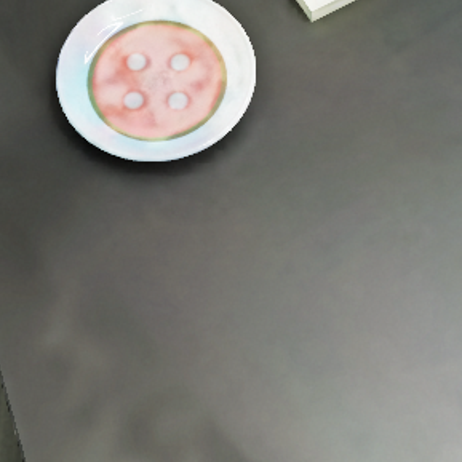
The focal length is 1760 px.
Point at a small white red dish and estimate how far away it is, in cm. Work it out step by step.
Pixel: (191, 72)
Opposite edges: (56, 74), (255, 74)
Apparent size = 255 - 56 = 199 px
Actual size ≈ 8.8 cm
Depth = focal length × actual size / apparent size = 1760 × 8.8 / 199 = 77.8 cm
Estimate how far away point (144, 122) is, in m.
0.77
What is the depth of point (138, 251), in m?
0.74
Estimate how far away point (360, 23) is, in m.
0.79
